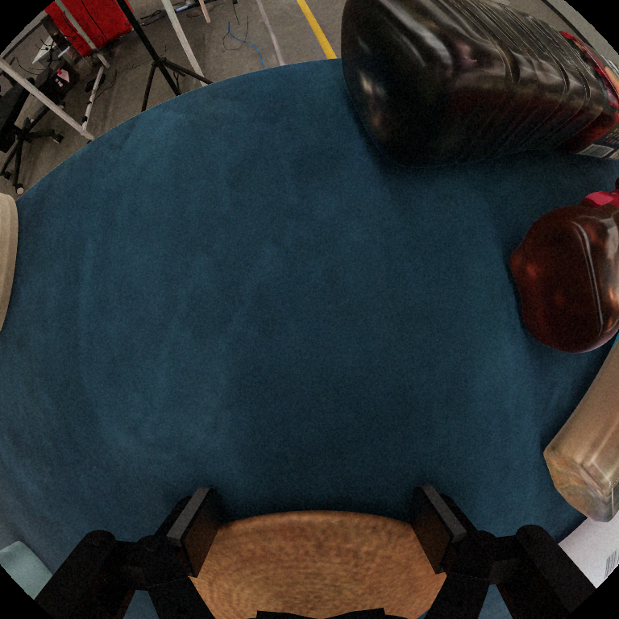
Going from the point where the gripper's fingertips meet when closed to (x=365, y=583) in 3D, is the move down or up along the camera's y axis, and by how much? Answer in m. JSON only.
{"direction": "down", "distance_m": 0.051}

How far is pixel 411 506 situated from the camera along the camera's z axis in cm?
9.5

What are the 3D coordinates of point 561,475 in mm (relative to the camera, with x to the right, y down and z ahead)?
(136, 90, 85)

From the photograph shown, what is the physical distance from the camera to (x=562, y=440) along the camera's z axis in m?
0.081

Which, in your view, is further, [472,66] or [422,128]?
[422,128]

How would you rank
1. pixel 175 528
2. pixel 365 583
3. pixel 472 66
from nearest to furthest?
pixel 472 66, pixel 175 528, pixel 365 583

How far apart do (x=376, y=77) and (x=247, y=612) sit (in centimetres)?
25.7

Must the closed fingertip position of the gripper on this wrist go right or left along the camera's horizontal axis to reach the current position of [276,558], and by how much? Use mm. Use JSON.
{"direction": "left", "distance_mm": 17}

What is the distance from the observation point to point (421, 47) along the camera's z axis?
0.146ft

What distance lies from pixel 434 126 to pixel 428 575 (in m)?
0.198

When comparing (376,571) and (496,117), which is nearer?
(496,117)

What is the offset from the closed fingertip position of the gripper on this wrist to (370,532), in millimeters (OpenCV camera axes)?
(23, 8, -14)

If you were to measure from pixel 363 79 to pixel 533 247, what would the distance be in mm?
88

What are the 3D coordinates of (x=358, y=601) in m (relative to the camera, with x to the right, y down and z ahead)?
(0.026, 0.156, 0.086)

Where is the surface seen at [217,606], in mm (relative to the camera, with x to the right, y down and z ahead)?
(-54, 173, 86)

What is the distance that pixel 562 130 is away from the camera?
0.230 feet

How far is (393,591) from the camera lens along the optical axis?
0.086 m

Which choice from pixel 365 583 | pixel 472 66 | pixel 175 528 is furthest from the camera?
pixel 365 583

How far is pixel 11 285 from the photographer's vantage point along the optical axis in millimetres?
100

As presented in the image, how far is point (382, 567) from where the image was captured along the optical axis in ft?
0.287

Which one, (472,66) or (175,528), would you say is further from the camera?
(175,528)

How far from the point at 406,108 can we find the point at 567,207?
6.7 centimetres

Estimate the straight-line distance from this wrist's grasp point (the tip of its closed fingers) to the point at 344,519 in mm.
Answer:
17

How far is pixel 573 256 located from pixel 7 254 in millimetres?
277

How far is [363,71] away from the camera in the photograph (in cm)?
7.0

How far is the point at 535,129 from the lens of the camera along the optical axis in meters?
0.071

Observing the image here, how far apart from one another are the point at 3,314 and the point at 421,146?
244 millimetres
